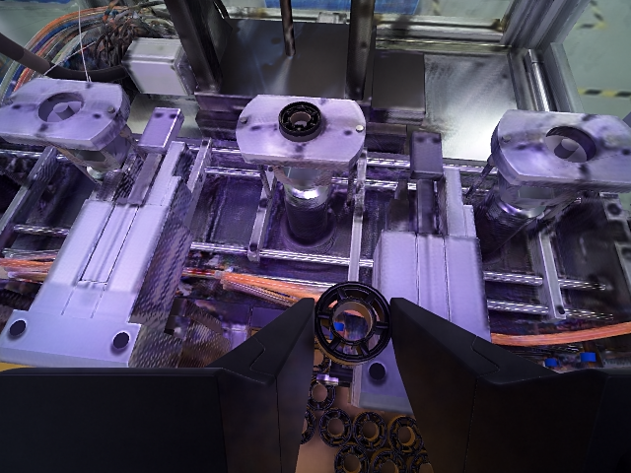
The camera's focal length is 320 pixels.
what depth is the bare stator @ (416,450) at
9.4 in
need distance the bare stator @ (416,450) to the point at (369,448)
1.4 in
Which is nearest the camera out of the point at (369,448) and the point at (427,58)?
the point at (369,448)
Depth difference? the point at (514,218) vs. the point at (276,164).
1.3 in
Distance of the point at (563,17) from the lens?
24.6 in
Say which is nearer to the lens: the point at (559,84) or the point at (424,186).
the point at (424,186)
